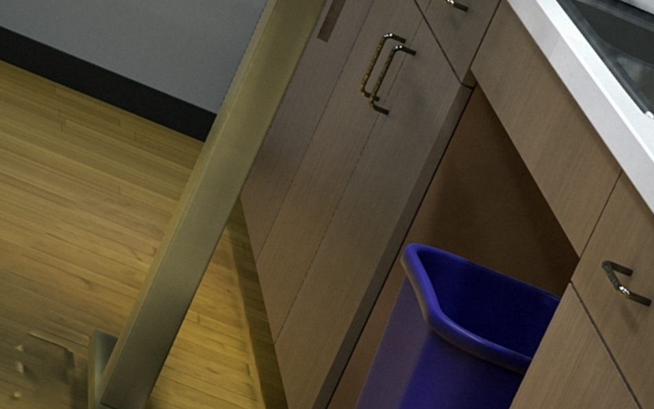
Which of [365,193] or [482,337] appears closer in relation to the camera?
[482,337]

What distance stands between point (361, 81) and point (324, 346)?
642mm

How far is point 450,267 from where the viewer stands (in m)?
4.012

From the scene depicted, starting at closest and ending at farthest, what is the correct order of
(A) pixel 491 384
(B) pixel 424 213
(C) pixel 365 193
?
(A) pixel 491 384, (B) pixel 424 213, (C) pixel 365 193

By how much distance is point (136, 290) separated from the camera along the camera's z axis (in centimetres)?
506.4

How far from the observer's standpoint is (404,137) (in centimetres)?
448.7

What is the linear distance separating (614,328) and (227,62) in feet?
10.292

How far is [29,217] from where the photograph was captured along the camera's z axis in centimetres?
519.9

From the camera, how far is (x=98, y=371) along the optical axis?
4244mm

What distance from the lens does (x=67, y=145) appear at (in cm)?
577.3

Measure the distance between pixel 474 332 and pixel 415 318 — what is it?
0.231 m

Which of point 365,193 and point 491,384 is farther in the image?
point 365,193

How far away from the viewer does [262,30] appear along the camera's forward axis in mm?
4003

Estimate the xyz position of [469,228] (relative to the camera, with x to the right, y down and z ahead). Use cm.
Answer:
(20.4, 3.4, 432.6)

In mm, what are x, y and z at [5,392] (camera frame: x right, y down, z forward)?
(-457, 267, 4313)

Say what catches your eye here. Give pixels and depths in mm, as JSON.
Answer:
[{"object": "low door", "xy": [417, 136], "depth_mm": 4406}]

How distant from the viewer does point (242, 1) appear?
6.207 m

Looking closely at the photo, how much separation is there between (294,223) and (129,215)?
55.3 cm
